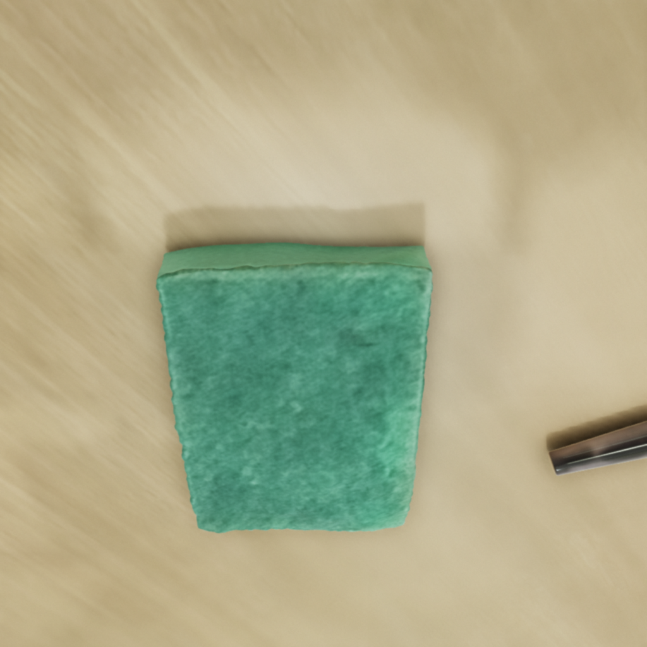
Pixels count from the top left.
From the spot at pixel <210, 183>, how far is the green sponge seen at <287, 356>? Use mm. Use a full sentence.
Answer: The Euclidean distance from the spot at pixel <210, 183> to the green sponge seen at <287, 356> measures 44 mm.
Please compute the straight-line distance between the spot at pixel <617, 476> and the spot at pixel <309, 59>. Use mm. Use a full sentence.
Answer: Between the spot at pixel <617, 476> and the spot at pixel <309, 59>, the distance is 149 mm.
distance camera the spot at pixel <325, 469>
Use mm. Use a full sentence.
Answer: In camera coordinates, the spot at pixel <325, 469> has a depth of 162 mm.
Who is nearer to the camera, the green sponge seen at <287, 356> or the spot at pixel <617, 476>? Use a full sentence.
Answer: In the comparison between the green sponge seen at <287, 356> and the spot at pixel <617, 476>, the closer to the camera is the green sponge seen at <287, 356>.
